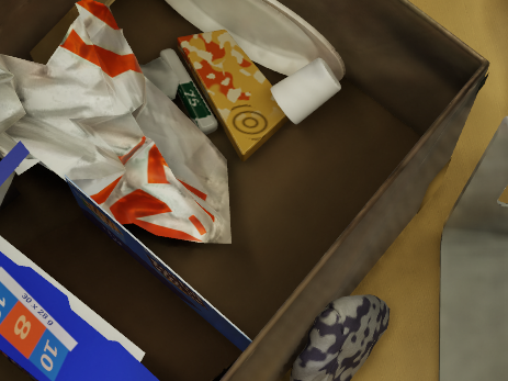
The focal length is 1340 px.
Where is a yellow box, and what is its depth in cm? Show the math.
Location: (250, 96)
Edge pixels: (206, 33), (266, 140)
Size in pixels = √((266 − 206)² + (140 − 33)²) = 123 px
Real size ≈ 11.7 cm
Depth = focal length × real size / size in pixels = 1340 × 11.7 / 123 = 127.5 cm
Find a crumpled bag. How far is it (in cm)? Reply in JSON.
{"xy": [155, 149], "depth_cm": 115.2}
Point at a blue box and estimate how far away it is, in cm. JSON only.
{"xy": [166, 348], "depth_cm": 119.1}
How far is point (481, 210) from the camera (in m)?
1.261
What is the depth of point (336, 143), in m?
1.253
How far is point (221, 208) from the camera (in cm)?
118.4
